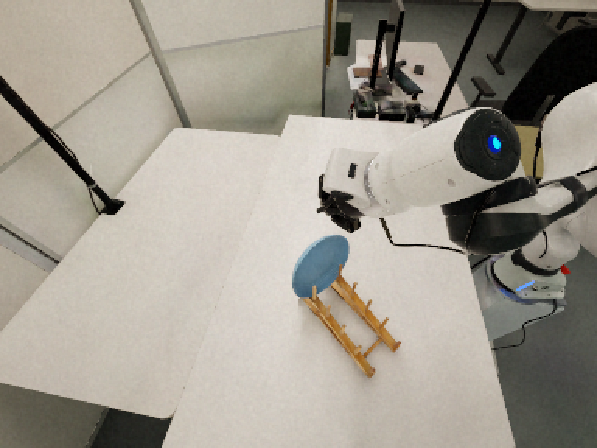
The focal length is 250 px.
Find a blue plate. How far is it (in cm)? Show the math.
Position in the image: (324, 271)
Opposite edges: (293, 290), (346, 238)
Size in pixels = √((346 − 293)² + (290 − 238)²) = 74 px
True size ≈ 19.8 cm
Depth = focal length × true size / size in pixels = 250 × 19.8 / 74 = 66.9 cm
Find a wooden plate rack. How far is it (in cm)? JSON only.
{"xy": [363, 308], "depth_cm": 72.0}
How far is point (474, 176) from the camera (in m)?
0.231
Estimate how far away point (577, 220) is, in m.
0.678
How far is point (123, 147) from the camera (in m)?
1.152
